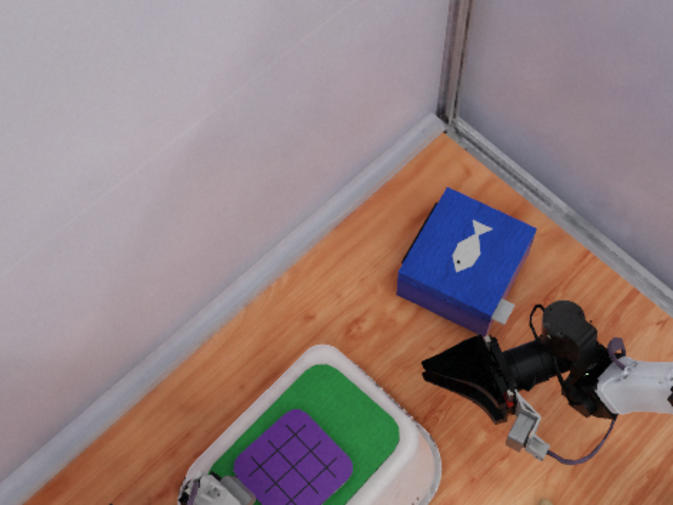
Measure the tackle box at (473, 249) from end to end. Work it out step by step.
Real size: about 18.7 cm
Opposite edges: (442, 317), (493, 208)
Size in pixels = sqrt((493 - 442)^2 + (317 - 208)^2) = 120 px
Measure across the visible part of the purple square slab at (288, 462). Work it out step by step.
Real size: about 12.1 cm
Opposite edges: (261, 433), (324, 502)
Size in pixels = sqrt((324 - 261)^2 + (502 - 433)^2) = 93 px
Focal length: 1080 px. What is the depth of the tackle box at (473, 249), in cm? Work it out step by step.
Depth = focal length * real size / size in pixels = 1080 * 18.7 / 120 = 168.3 cm
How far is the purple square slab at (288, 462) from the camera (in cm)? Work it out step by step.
Depth = focal length * real size / size in pixels = 1080 * 12.1 / 93 = 140.5 cm
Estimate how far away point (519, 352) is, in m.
1.455
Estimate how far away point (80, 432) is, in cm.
157.7
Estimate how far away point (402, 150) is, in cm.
182.8
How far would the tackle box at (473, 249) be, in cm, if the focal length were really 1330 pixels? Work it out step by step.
Depth = focal length * real size / size in pixels = 1330 * 18.7 / 120 = 207.3 cm
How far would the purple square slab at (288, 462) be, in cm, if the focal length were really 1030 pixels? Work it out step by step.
Depth = focal length * real size / size in pixels = 1030 * 12.1 / 93 = 134.0 cm
